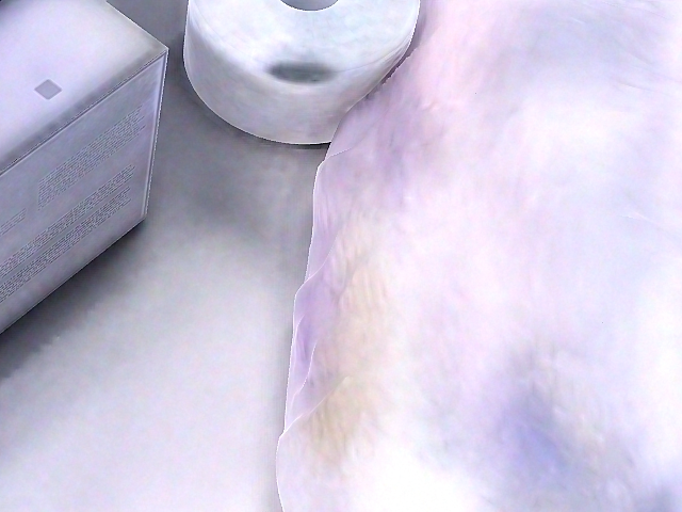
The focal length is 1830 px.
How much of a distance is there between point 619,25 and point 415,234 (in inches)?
4.13

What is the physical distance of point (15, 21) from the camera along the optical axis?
1.696 feet

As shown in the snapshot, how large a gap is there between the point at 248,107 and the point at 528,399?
6.21 inches

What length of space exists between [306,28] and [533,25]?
7.3 centimetres

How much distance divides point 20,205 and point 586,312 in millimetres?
161

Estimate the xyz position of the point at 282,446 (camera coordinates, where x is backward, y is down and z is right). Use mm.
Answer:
(-518, 54, -16)

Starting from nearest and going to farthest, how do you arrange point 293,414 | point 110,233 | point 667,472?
point 667,472 → point 293,414 → point 110,233

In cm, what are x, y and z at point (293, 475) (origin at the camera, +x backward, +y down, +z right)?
(-50.8, 6.1, -1.3)

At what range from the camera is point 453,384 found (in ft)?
1.652

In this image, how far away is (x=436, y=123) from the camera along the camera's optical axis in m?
0.572

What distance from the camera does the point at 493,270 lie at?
526mm

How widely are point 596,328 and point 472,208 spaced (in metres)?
0.057

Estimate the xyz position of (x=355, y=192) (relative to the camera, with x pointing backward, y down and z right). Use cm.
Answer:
(-56.2, -1.9, 0.4)

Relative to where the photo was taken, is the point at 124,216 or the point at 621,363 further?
the point at 124,216

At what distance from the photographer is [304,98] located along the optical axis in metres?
0.590

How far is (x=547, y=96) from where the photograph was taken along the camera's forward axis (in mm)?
572

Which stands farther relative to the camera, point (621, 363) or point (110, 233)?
point (110, 233)

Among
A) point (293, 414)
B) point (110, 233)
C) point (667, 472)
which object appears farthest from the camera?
point (110, 233)

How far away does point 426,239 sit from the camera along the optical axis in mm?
538

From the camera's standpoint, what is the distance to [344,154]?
57.5 centimetres

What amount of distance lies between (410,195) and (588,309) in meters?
0.070

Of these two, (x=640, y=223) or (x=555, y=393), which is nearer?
(x=555, y=393)

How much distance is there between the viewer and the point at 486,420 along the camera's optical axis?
1.617 feet
